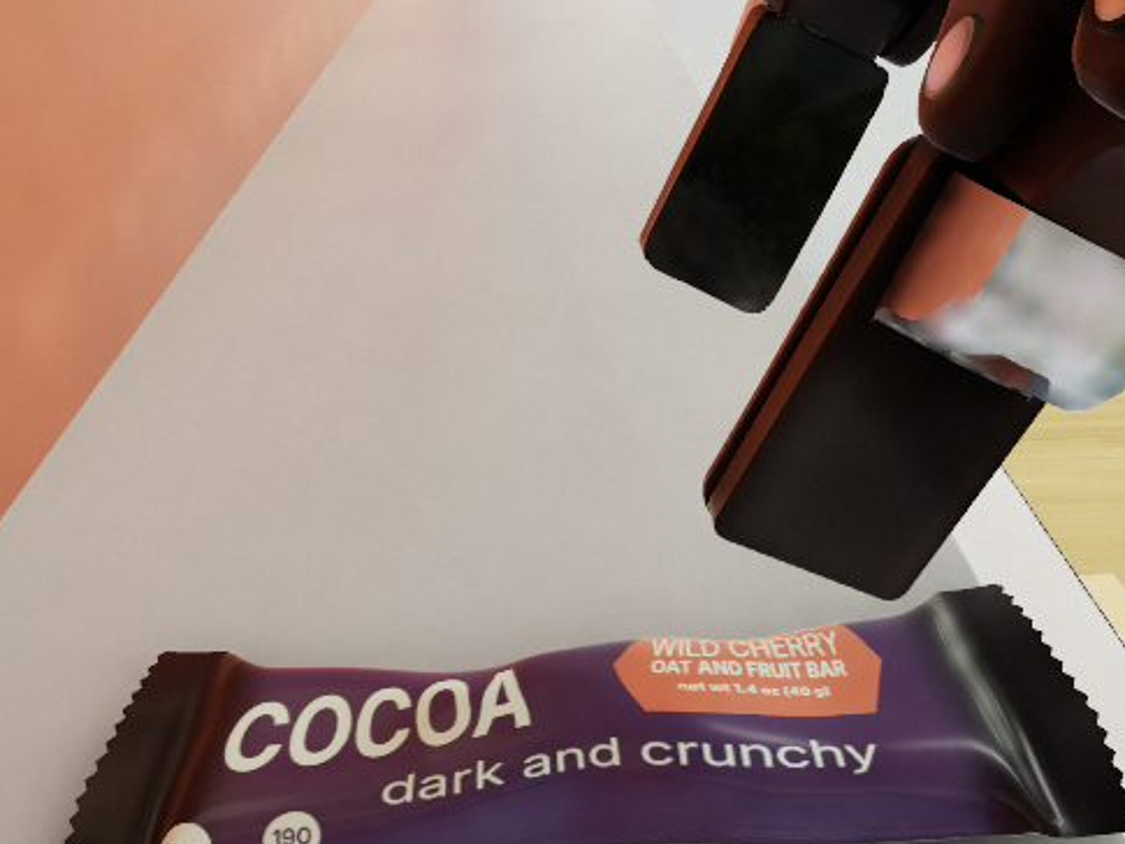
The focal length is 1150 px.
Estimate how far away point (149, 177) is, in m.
0.35
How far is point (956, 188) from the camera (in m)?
0.09
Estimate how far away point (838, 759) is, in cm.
15.5
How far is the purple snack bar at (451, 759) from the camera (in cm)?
16.4
